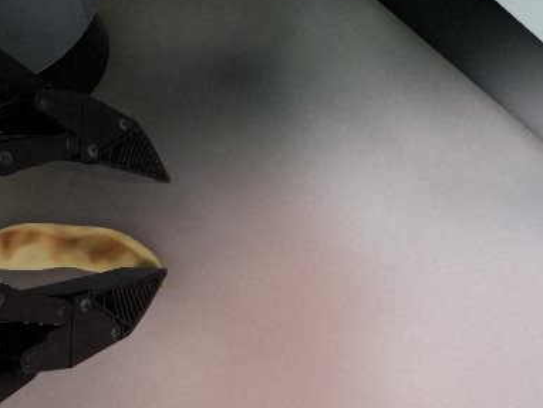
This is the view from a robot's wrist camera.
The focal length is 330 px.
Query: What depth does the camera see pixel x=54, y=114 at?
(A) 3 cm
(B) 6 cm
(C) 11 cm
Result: C
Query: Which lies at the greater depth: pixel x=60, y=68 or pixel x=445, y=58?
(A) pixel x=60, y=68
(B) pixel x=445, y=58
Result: B
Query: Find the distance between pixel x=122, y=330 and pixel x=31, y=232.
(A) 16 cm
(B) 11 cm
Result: B
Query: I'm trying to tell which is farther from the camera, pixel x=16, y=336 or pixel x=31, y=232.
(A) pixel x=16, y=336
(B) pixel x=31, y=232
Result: B
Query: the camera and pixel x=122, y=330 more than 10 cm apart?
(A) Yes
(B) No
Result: A
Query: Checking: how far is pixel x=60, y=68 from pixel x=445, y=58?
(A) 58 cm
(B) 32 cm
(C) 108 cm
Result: B
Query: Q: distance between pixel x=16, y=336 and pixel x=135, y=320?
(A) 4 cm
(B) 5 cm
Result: B
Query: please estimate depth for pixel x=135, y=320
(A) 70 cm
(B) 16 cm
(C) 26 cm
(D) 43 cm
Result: B
